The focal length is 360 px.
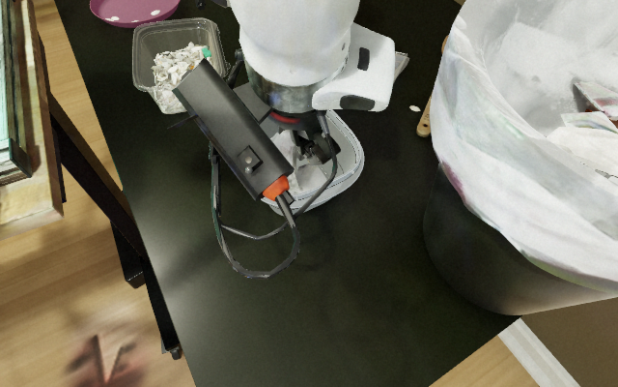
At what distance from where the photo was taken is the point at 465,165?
26.0cm

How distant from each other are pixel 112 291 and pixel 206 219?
0.886m

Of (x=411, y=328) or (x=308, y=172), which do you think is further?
(x=308, y=172)

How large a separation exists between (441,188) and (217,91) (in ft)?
0.809

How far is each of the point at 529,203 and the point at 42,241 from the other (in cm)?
150.1

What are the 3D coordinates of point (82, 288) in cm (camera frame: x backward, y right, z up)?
(-116.6, -73.8, -31.0)

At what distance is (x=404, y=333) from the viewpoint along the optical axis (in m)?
0.410

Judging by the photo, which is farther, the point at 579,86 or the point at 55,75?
the point at 55,75

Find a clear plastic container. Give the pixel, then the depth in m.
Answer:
(202, 32), 0.652 m

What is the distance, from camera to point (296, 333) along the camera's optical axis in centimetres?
40.8

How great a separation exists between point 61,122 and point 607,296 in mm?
816

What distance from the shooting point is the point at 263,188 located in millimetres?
305

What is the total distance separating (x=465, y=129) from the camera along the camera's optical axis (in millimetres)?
246

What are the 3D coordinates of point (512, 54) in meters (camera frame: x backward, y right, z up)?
(-0.349, 0.198, 0.135)

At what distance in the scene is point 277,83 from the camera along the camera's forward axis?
0.275 m

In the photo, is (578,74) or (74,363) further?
(74,363)

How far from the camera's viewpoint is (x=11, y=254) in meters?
1.226

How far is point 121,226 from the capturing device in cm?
91.8
